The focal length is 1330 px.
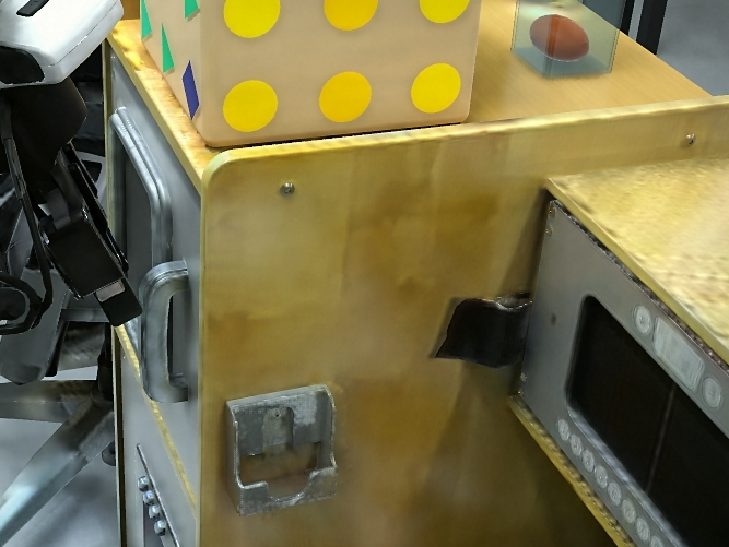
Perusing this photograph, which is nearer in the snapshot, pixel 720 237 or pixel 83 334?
pixel 720 237

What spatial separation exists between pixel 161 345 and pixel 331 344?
0.365 feet

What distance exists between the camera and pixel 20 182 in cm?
67.1

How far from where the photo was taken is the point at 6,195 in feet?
5.607

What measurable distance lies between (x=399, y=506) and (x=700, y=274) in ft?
1.020

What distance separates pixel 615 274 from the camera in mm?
800

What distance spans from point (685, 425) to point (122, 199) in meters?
0.459

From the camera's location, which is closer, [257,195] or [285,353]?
[257,195]

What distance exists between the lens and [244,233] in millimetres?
793

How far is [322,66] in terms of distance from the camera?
80.5 cm

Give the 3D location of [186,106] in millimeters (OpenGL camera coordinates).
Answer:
(-112, 105, -836)

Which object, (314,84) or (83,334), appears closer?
(314,84)

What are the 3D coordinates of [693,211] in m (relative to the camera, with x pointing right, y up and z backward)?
(0.207, 0.039, -0.835)

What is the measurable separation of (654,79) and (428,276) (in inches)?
9.35

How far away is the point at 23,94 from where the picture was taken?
71.2 centimetres

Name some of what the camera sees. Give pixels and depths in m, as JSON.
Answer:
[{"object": "clear container", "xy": [563, 25], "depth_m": 0.921}]

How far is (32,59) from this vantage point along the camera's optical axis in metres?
0.663

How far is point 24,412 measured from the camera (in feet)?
6.487
